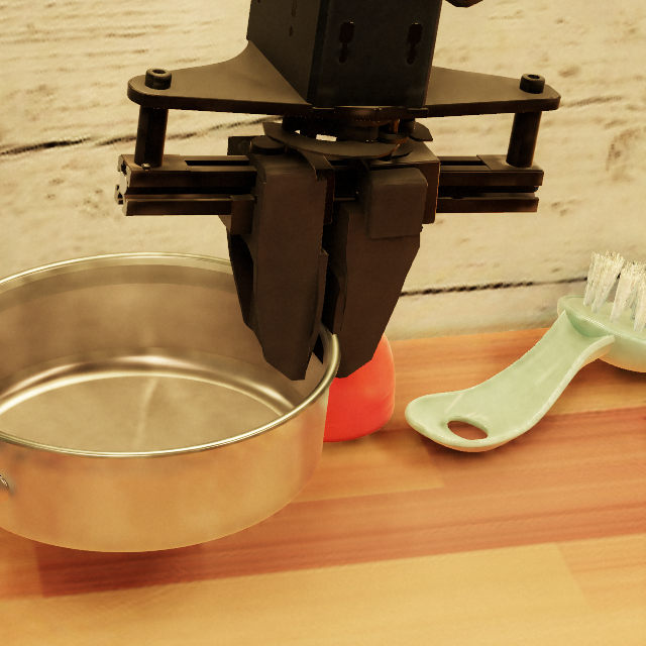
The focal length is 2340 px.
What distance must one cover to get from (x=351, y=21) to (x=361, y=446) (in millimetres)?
140

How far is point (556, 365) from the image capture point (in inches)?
24.14

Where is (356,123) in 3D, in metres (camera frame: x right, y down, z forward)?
(0.007, -0.043, 0.509)

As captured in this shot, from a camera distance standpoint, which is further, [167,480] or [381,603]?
[381,603]

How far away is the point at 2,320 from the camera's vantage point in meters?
0.56

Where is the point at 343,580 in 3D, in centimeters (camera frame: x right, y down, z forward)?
(0.5, 6.0, 54.4)

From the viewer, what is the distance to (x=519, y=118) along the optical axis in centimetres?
53.3

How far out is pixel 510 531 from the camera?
0.56 metres

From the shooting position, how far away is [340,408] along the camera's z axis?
593mm

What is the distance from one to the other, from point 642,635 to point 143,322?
14.3cm

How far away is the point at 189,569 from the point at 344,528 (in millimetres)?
41

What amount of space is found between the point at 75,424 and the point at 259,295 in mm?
61

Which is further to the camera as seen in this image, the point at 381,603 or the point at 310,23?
the point at 381,603

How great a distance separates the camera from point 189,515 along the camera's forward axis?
496 millimetres

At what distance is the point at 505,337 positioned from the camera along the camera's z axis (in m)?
0.65

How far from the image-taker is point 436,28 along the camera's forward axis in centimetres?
50.5

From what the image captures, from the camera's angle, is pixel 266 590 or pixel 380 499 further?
pixel 380 499
